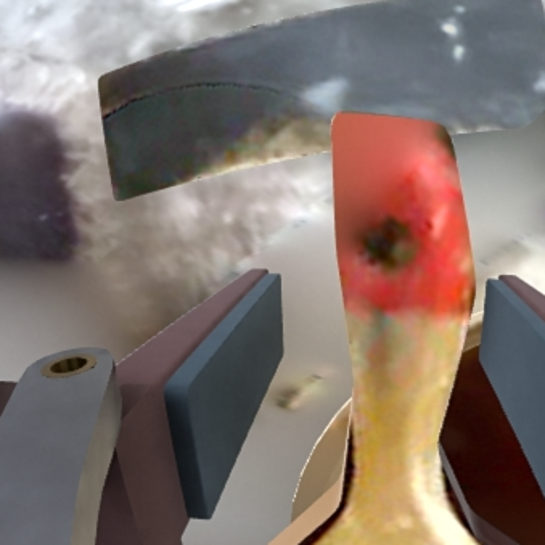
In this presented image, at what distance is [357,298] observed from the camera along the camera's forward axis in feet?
0.344

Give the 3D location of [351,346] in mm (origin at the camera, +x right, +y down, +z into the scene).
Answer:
(17, 16, 107)

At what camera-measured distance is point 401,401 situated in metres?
0.108

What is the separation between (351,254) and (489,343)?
3.5 centimetres

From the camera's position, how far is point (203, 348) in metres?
0.065

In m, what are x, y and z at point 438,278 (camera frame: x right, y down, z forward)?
(0.035, 0.001, 0.101)

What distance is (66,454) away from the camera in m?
0.030

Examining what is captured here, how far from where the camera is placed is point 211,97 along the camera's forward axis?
6.15 inches

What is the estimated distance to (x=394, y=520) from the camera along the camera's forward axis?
0.379 feet

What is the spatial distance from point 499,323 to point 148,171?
0.407 feet

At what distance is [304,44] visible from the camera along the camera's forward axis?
0.147 metres

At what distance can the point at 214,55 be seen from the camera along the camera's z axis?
0.502ft

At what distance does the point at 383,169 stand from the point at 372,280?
0.024 meters

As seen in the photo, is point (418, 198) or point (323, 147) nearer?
point (418, 198)

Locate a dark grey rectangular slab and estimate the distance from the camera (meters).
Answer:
(161, 132), 0.162 meters

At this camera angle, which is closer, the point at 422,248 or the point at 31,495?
the point at 31,495

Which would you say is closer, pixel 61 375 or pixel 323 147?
pixel 61 375

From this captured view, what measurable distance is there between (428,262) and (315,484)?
0.247 ft
